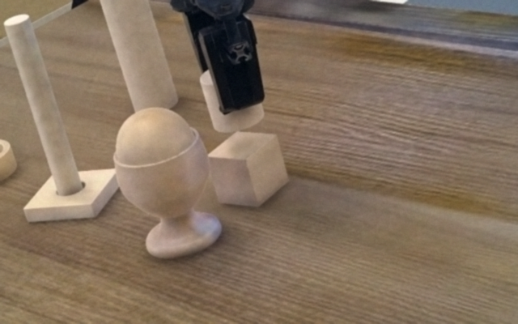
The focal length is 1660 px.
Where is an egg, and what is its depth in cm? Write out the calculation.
Pixel: (155, 145)
Endpoints: (115, 147), (187, 123)
Apparent size = sqrt((187 - 115)^2 + (147 - 123)^2) = 76 px
Real size: about 4.0 cm
Depth = focal length * real size / apparent size = 1660 * 4.0 / 76 = 87.4 cm
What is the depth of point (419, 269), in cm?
81.0
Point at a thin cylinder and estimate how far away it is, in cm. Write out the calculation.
Pixel: (53, 143)
Endpoints: (15, 16), (71, 195)
Apparent size = sqrt((71 - 15)^2 + (195 - 16)^2) = 188 px
Real size: about 11.2 cm
Depth = focal length * real size / apparent size = 1660 * 11.2 / 188 = 98.9 cm
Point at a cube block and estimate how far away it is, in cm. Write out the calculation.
Pixel: (256, 167)
Endpoints: (212, 178), (283, 159)
Apparent size = sqrt((283 - 212)^2 + (178 - 159)^2) = 73 px
Real size: about 4.1 cm
Depth = focal length * real size / apparent size = 1660 * 4.1 / 73 = 93.2 cm
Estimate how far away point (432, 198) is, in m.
0.873
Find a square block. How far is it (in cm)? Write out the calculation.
Pixel: (84, 205)
Endpoints: (31, 198), (114, 192)
Apparent size = sqrt((114 - 31)^2 + (198 - 192)^2) = 83 px
Real size: about 4.9 cm
Depth = focal length * real size / apparent size = 1660 * 4.9 / 83 = 98.0 cm
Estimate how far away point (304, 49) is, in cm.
110.7
